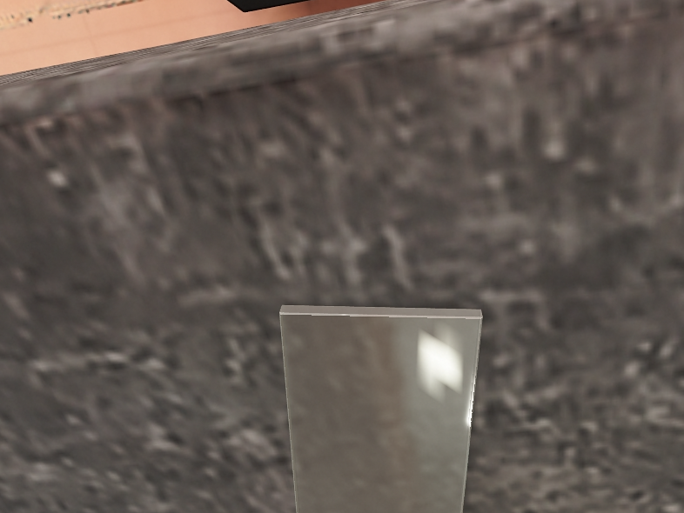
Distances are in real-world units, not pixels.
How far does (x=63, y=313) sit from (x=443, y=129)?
0.075 metres

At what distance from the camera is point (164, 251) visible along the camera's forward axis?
0.105 m

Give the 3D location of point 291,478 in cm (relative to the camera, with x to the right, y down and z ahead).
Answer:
(-1.1, 4.7, 12.7)

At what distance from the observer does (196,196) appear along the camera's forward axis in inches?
3.94

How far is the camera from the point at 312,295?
0.349 ft

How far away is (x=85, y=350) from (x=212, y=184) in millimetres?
44

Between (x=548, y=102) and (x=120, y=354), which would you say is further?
(x=120, y=354)

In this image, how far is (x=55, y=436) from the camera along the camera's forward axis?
0.127m

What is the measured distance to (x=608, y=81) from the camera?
0.087 m

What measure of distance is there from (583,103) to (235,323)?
0.068 meters

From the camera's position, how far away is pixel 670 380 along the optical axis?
0.108 m

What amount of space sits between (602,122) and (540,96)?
10mm

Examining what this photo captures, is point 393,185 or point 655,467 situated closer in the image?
point 393,185

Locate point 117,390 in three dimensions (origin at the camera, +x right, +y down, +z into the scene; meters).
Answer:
(-0.044, 0.026, 0.120)

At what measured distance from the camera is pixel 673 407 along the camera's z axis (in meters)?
0.111

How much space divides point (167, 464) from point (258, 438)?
2.2cm

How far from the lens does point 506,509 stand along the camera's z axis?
0.412 ft

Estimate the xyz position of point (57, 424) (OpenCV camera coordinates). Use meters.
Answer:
(-0.058, 0.035, 0.125)

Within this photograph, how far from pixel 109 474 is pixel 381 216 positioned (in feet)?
0.275

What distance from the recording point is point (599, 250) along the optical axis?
9.8cm

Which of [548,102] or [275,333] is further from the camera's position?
[275,333]
